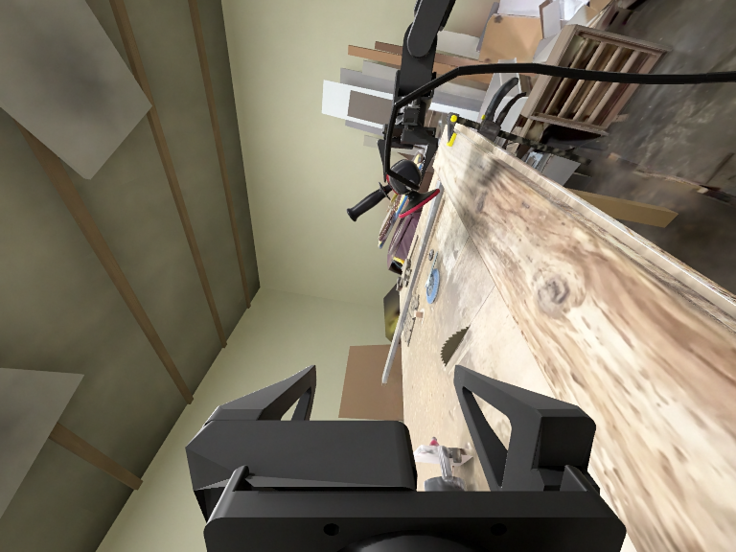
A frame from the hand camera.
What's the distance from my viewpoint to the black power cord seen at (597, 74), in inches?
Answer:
8.7 in
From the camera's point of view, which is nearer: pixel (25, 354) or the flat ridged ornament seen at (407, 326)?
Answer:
the flat ridged ornament seen at (407, 326)
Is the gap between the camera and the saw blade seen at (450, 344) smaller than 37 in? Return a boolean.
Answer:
true
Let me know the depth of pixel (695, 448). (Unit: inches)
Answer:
6.1 in
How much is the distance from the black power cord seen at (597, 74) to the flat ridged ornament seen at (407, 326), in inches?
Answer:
34.6 in
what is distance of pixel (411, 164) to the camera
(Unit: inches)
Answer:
15.6 in
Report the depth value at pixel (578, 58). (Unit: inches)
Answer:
45.6 in
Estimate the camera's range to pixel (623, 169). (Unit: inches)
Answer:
47.5 in
